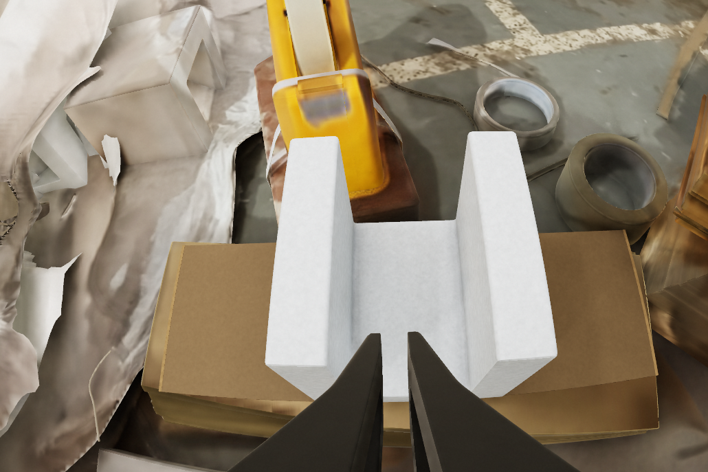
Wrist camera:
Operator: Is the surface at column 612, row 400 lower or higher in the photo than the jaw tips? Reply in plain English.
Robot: In the photo, the surface at column 612, row 400 appears lower than the jaw tips.
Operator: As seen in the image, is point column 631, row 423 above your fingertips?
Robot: No.
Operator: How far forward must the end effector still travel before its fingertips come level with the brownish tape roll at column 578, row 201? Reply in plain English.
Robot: 24.4 centimeters from the fingertips.
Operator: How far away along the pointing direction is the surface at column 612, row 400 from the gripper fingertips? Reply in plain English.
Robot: That'd be 10.5 centimeters.
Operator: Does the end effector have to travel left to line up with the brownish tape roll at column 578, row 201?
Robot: no
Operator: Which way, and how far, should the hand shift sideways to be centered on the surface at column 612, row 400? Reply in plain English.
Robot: 16.3 centimeters right to line up with the surface at column 612, row 400.
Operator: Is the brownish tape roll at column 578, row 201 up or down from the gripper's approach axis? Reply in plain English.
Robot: To aim directly at the brownish tape roll at column 578, row 201, the end effector must shift, in its own frame, down.
